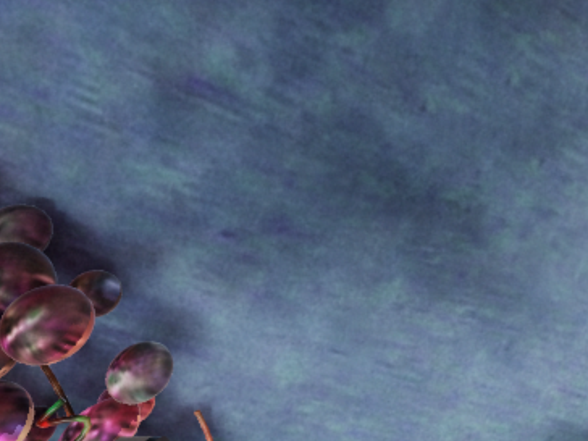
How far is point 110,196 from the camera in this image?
0.548 feet

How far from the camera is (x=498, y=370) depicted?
0.16m

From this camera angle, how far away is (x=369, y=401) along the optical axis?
0.17 metres

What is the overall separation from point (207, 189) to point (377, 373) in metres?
0.08

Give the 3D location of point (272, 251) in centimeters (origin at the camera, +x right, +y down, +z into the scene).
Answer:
(-0.2, 0.8, 16.4)

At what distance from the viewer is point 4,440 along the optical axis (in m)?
0.15

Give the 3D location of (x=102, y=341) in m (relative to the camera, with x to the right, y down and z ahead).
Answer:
(-0.050, 0.035, 0.180)

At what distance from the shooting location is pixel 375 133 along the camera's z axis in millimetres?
149

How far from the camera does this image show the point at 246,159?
157 millimetres

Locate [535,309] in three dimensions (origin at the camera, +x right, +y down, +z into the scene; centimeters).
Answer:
(8.0, 2.9, 15.4)

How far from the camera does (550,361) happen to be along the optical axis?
15.8cm

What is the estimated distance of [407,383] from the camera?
0.17 m

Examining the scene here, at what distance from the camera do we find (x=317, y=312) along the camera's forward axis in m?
0.17
